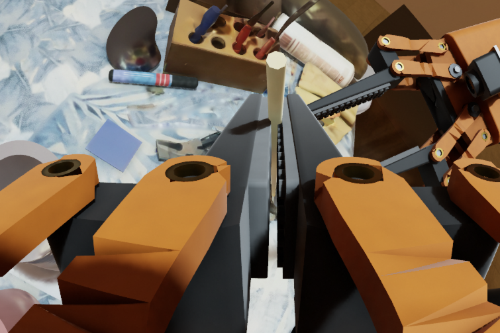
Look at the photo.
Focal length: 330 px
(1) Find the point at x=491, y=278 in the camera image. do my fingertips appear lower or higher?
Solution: higher
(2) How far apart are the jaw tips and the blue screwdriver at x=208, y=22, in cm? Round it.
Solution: 39 centimetres
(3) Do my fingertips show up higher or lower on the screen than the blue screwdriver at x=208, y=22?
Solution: lower
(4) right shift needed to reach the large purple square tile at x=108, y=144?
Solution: no
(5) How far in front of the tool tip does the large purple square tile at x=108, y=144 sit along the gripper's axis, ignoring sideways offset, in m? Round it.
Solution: 0.28 metres
